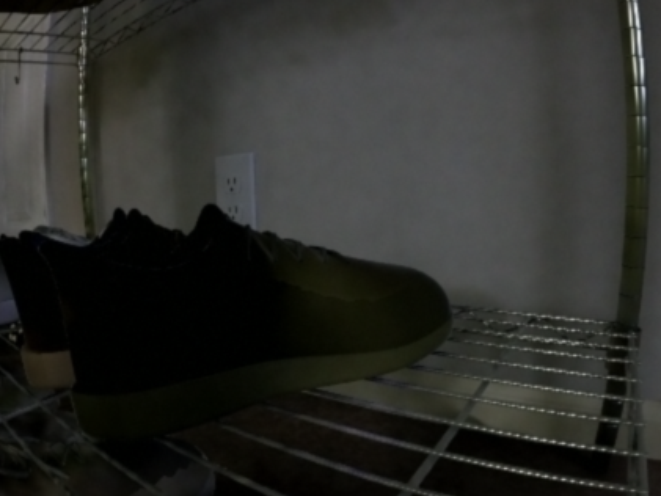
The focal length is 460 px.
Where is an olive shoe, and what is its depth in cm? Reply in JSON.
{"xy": [247, 284], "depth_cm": 24.2}
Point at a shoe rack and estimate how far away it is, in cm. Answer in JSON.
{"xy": [606, 434], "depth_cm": 37.9}
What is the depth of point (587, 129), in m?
0.380
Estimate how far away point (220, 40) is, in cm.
56.2
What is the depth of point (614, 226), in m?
0.389
